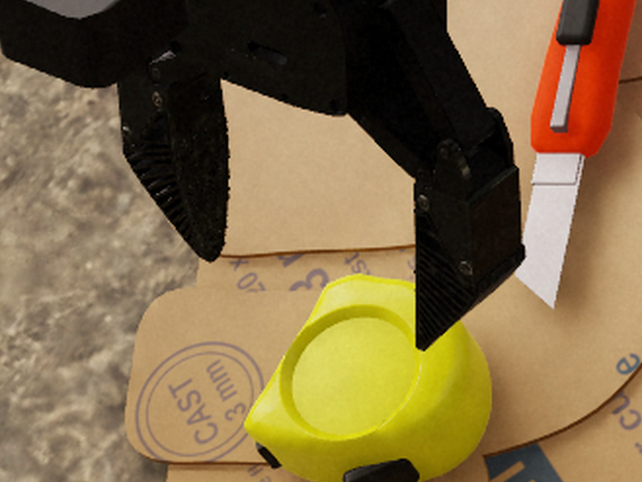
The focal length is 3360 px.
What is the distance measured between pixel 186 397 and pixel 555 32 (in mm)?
200

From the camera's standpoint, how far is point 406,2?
1084mm

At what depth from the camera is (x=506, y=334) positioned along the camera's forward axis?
1.254 metres

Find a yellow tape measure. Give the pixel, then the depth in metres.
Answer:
(422,422), 1.204 metres

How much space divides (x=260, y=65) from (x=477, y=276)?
0.100 meters

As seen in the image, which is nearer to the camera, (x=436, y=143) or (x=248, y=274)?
(x=436, y=143)

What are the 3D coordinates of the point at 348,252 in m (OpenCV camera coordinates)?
(0.011, 0.005, 1.303)

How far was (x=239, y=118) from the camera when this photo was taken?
1352mm

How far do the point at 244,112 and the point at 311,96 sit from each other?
259 mm

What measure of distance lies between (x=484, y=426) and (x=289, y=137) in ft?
0.553

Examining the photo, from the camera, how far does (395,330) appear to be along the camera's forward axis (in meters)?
1.229

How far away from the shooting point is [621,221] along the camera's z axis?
126.0 cm

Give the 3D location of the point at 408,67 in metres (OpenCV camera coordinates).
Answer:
(0.028, -0.056, 1.085)

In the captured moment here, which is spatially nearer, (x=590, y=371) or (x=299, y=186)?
(x=590, y=371)

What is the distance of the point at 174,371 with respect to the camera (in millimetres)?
1302

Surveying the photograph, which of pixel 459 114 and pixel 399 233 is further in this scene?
pixel 399 233

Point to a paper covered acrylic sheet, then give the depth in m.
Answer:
(627, 432), 1.218 m

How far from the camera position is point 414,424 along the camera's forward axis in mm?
1204

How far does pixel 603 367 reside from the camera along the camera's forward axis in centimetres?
123.2

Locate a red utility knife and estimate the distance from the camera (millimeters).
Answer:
[572, 98], 1272 millimeters
